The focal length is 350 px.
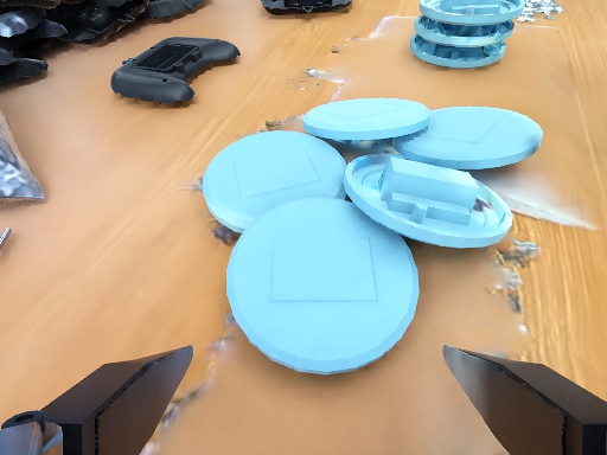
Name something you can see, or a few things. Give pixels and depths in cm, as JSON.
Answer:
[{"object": "black controller back shell", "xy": [173, 57], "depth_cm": 36.2}]

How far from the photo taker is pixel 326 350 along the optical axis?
0.468 ft

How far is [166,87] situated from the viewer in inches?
11.94

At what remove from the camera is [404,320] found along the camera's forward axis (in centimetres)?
15.1

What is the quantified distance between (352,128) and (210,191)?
0.094 m

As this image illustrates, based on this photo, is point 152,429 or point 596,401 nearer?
point 596,401

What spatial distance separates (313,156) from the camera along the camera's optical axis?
223 millimetres

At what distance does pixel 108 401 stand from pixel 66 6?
20.49 inches

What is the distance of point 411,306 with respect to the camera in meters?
0.155

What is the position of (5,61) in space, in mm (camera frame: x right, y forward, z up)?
(-286, 339, 160)

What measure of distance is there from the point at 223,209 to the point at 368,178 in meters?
0.085

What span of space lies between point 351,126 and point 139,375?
180 mm

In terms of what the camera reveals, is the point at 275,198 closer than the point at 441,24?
Yes

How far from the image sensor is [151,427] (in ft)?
0.295

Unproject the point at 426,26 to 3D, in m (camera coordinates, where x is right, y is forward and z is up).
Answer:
(0.124, 0.356, 0.203)

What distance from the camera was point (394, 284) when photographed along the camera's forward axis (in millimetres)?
159

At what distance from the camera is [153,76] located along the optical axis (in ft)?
1.024

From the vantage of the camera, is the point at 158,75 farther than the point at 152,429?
Yes
